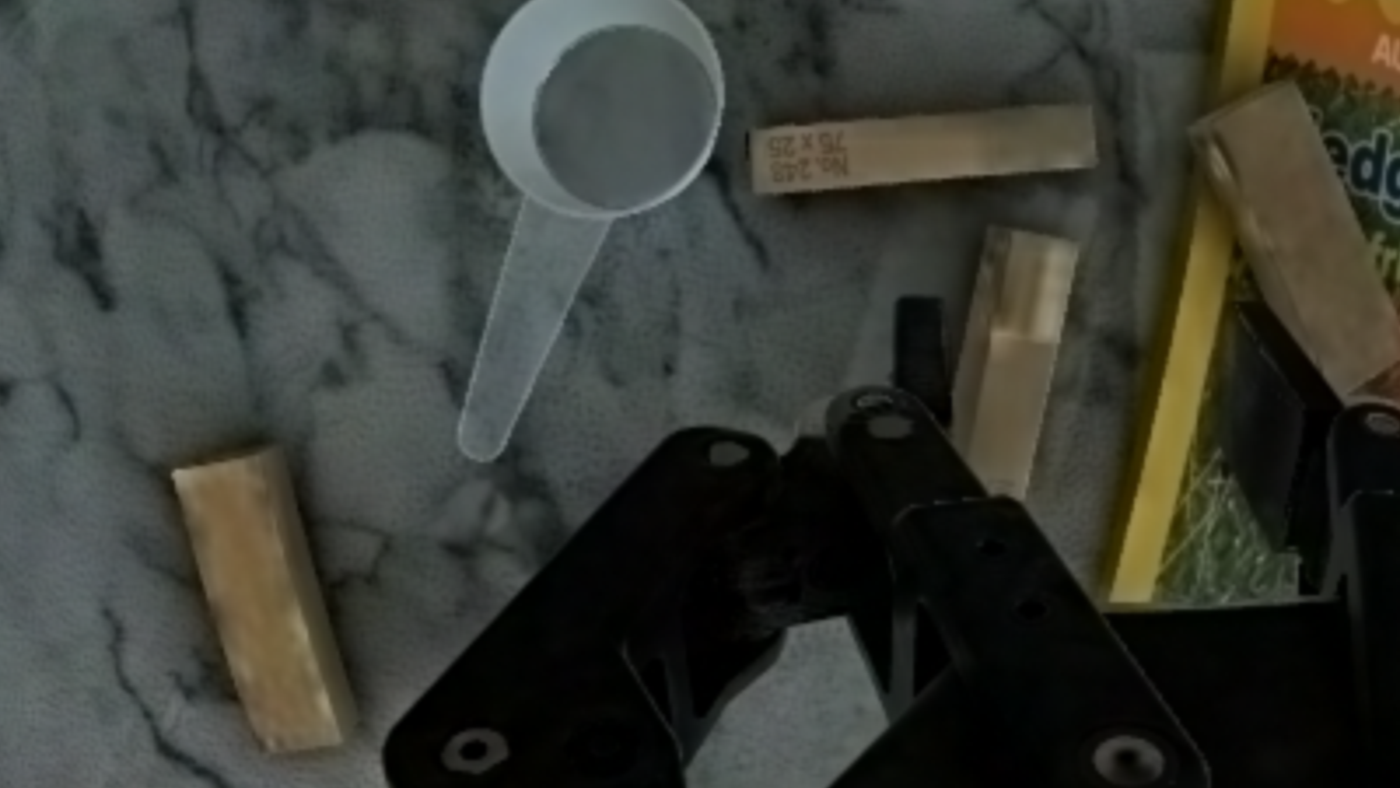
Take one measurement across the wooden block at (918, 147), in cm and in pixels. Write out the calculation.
Actual size ≈ 7.5 cm
Endpoints: (749, 162), (1094, 132)
Apparent size = √((1094 - 749)² + (162 - 132)²) = 346 px
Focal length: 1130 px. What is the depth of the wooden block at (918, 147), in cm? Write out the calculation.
Distance from the camera = focal length × actual size / apparent size = 1130 × 7.5 / 346 = 24.5 cm
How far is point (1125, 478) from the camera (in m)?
0.276
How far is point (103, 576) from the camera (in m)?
0.250
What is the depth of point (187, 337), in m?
0.247
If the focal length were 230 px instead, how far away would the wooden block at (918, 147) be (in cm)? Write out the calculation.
Distance from the camera = focal length × actual size / apparent size = 230 × 7.5 / 346 = 5.0 cm
